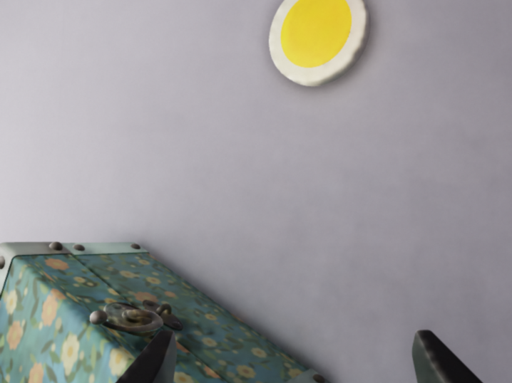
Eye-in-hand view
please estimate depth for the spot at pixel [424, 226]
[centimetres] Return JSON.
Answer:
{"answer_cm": 21.2}
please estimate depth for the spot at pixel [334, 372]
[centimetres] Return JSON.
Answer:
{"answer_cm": 22.8}
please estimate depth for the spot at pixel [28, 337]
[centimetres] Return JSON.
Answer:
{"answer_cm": 21.5}
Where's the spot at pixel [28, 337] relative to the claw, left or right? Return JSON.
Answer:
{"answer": "left"}
